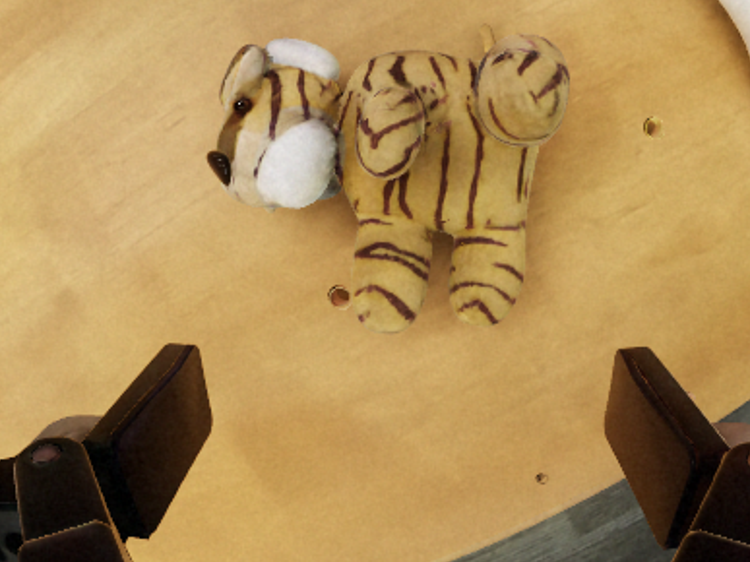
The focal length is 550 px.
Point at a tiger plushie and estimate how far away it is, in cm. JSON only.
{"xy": [404, 157], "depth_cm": 14.2}
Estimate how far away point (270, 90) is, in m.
0.18
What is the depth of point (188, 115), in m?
0.23
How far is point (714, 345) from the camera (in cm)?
23.7
